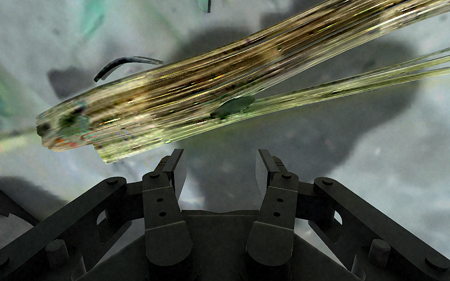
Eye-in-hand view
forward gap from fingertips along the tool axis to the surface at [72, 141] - 8.0 centimeters
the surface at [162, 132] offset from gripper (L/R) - 6.3 centimeters left
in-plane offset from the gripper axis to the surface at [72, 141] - 15.4 centimeters left, 1.1 centimeters down
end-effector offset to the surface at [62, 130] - 16.1 centimeters left, 0.1 centimeters up, 7.8 centimeters forward
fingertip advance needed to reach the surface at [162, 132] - 9.0 centimeters
